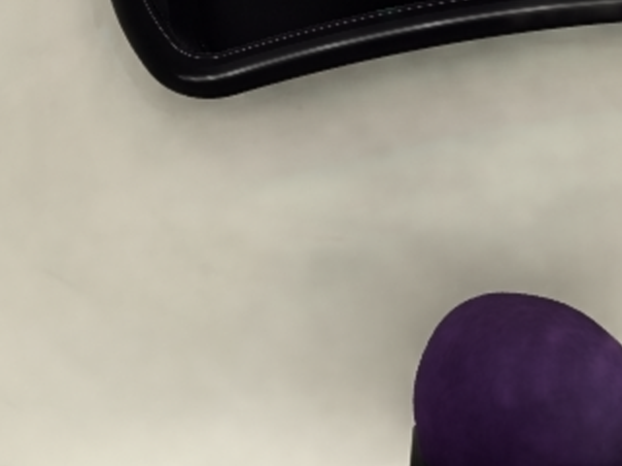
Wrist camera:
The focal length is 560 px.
Q1. What's the distance from my viewpoint to the surface at (218,406)? I need it in millimeters. Digits only.
A1. 221

Q2. The surface at (533,342): less than 300 millimetres from camera?
A2. Yes.

Q3. Find out if the surface at (331,317) is farther than 90 millimetres from the camera
A3. Yes.

Q4. What's the depth to the surface at (61,8)? I need it in millimeters. Digits only.
A4. 227

Q5. I want to know how far the surface at (558,263) is from the camera. I need it in millimeters. Digits only.
A5. 192

